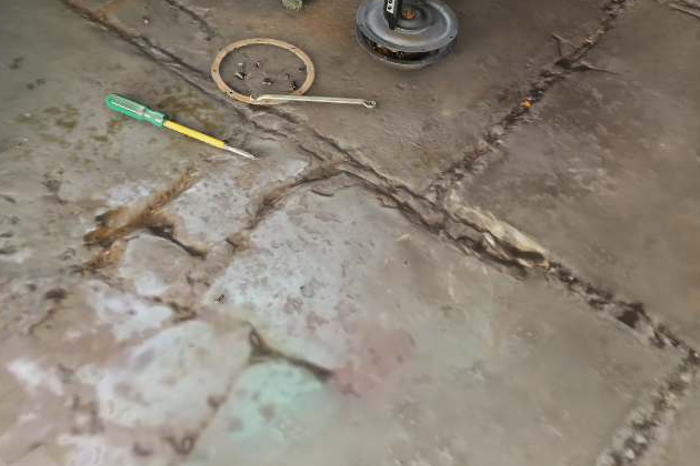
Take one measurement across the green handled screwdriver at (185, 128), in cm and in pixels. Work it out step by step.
Real span ≈ 21.1 cm
Edge pixels: (106, 97), (256, 156)
Apparent span = √((256 - 106)² + (156 - 97)²) = 161 px
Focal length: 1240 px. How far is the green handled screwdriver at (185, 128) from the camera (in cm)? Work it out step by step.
Distance from the camera = focal length · real span / apparent span = 1240 · 21.1 / 161 = 162.5 cm
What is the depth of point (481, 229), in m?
1.484
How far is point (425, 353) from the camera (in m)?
1.335
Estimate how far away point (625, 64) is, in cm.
173.5
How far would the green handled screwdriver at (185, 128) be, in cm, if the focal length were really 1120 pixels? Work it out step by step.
Distance from the camera = focal length · real span / apparent span = 1120 · 21.1 / 161 = 146.8 cm
